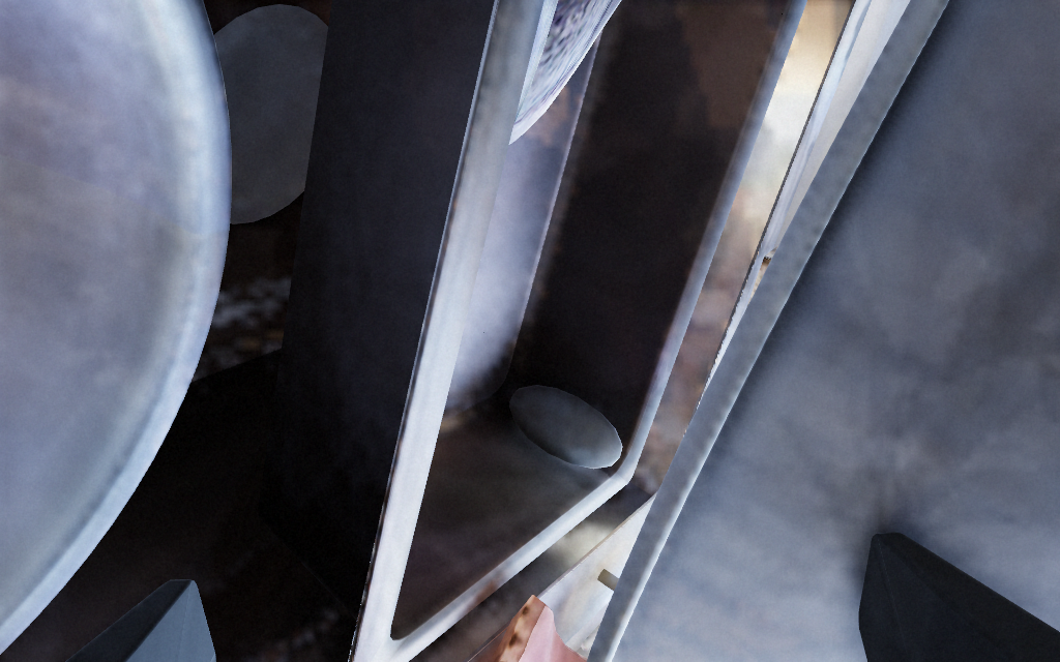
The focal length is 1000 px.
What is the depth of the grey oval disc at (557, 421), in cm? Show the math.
Physical size ≈ 6.9 cm
Edge pixels: (514, 393), (616, 461)
Apparent size = √((616 − 514)² + (461 − 393)²) = 123 px
Distance from the camera = focal length × physical size / apparent size = 1000 × 6.9 / 123 = 56.1 cm
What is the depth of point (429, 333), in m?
0.313
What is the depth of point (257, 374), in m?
0.578
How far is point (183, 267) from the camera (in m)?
0.327
